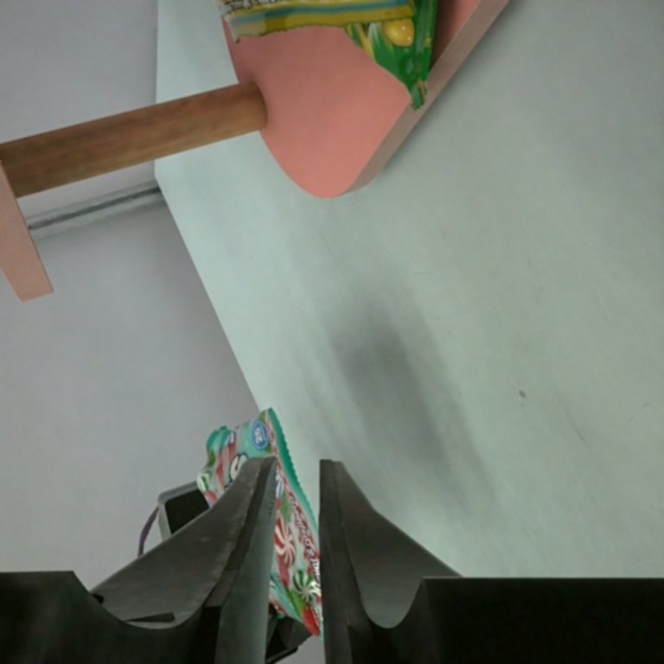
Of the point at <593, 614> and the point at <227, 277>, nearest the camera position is the point at <593, 614>.
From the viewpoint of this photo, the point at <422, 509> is 49.2 cm away.
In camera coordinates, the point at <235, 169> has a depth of 59.5 cm.
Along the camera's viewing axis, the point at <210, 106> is 38.7 cm out.
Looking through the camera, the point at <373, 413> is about 50.9 cm away.
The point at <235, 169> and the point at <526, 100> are 38.5 cm apart.
